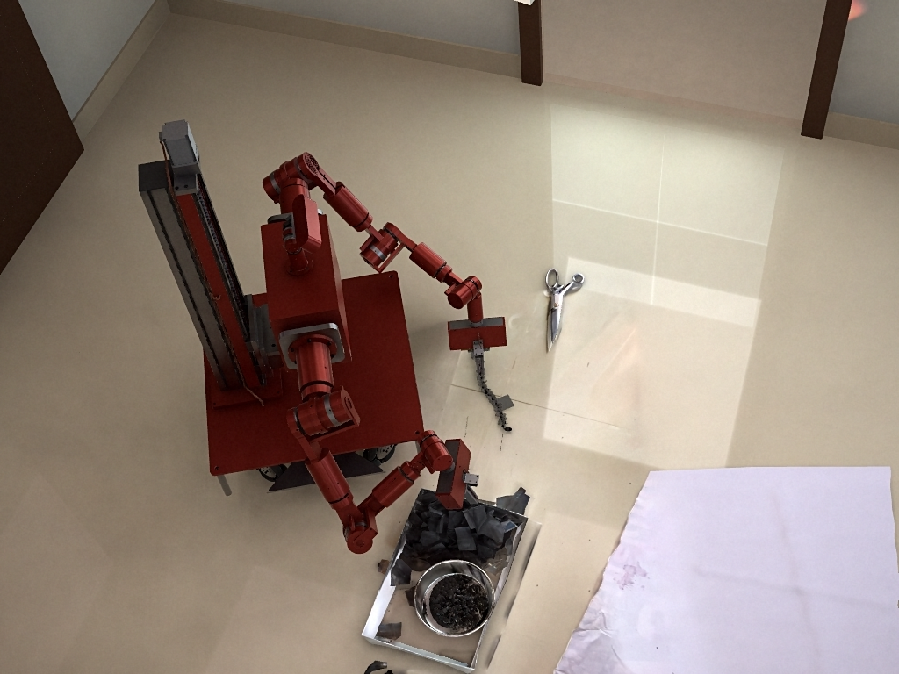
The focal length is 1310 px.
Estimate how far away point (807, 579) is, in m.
3.37
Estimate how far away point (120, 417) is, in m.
3.85
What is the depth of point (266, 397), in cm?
349.5
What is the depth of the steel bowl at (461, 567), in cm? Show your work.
Actual size ≈ 21.0 cm
Edge pixels: (413, 598), (494, 598)
Size in the image = 494 - 413 = 81 px
Depth = focal length · actual size / size in the image = 1310 · 21.0 / 81 = 339.6 cm
